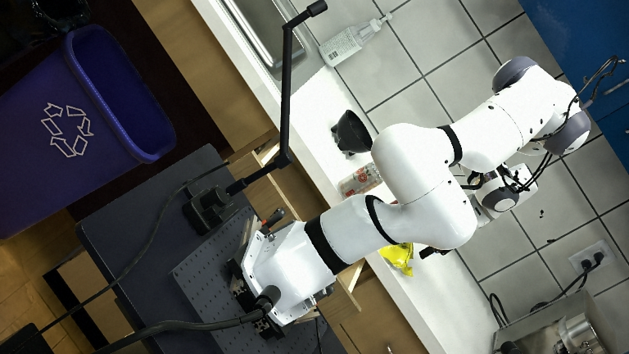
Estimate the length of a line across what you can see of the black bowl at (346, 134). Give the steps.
Actual span ≈ 10.5 cm
Opposite edges: (341, 116), (360, 153)
Span in pixels = √((360 − 341)² + (153 − 116)²) = 42 px
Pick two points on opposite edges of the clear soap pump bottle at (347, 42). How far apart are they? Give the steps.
Actual span ≈ 22.6 cm
Opposite edges: (323, 58), (391, 14)
Span in pixels = √((391 − 323)² + (58 − 14)²) = 81 px
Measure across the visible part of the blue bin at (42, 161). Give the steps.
Actual span ≈ 33.1 cm
Opposite edges: (28, 73), (91, 192)
Span in pixels = √((91 − 28)² + (192 − 73)²) = 135 px
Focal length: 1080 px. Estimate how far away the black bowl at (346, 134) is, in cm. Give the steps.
Distance = focal length × actual span / span in pixels = 1080 × 10.5 / 42 = 270.0 cm
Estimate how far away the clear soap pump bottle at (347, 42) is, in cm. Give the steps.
Distance = focal length × actual span / span in pixels = 1080 × 22.6 / 81 = 301.3 cm
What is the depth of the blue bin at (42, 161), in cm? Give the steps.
Distance = focal length × actual span / span in pixels = 1080 × 33.1 / 135 = 264.8 cm
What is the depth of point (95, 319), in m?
2.81
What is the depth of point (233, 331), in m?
1.88
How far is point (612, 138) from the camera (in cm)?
265.1
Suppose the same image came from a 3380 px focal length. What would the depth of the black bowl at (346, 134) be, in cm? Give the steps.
Distance = focal length × actual span / span in pixels = 3380 × 10.5 / 42 = 845.0 cm
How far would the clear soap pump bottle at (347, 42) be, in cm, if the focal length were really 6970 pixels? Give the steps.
Distance = focal length × actual span / span in pixels = 6970 × 22.6 / 81 = 1944.7 cm
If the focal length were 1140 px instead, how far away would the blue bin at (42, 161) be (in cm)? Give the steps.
Distance = focal length × actual span / span in pixels = 1140 × 33.1 / 135 = 279.5 cm
